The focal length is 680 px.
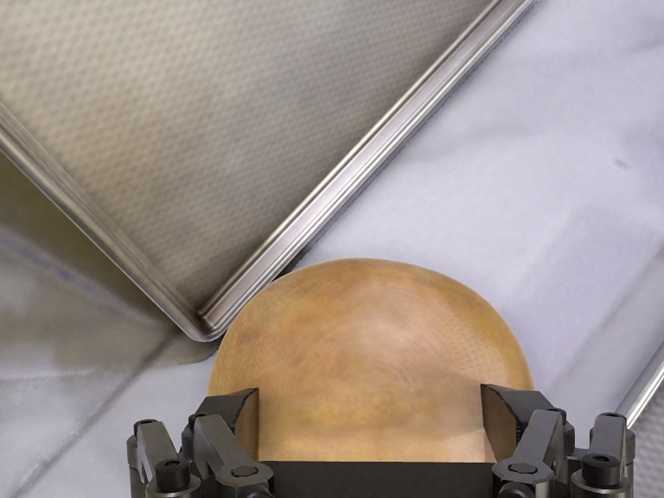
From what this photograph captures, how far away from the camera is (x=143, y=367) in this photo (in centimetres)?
28.7

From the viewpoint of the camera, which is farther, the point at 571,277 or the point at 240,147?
the point at 571,277

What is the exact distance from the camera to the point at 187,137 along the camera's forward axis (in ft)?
0.795

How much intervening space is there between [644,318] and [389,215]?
114mm

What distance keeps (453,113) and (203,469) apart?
222 millimetres

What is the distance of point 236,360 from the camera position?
0.777 feet

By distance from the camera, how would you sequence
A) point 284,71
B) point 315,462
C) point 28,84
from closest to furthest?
point 315,462
point 28,84
point 284,71

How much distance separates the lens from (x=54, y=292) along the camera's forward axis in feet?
0.985

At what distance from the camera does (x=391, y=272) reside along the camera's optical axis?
245 millimetres

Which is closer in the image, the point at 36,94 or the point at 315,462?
the point at 315,462

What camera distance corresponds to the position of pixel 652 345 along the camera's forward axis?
28.2 centimetres

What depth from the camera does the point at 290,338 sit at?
0.229 meters

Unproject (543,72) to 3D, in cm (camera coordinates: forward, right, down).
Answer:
(32.9, 10.1, -8.5)

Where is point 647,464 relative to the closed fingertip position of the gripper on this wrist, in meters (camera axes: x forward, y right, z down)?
(0.026, 0.109, 0.033)

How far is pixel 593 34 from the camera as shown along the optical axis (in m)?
0.336

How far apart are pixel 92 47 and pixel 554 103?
21.3cm

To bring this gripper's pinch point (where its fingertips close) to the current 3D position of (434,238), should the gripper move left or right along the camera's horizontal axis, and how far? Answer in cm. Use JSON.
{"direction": "right", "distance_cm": 3.3}

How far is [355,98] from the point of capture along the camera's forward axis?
294 mm

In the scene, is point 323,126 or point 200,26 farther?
point 323,126

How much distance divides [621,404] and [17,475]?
0.243m

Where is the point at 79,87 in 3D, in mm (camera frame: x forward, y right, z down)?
(207, -78, -50)

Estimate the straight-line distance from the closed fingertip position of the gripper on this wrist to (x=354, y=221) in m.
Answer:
0.091

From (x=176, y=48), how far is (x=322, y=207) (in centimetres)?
10.0

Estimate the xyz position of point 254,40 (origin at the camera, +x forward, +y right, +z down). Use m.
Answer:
(0.245, -0.028, -0.076)

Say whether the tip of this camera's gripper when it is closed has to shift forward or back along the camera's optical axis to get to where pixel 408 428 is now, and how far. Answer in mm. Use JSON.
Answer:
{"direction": "back", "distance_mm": 26}

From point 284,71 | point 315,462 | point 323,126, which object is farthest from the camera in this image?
point 323,126

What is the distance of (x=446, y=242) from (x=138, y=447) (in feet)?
0.592
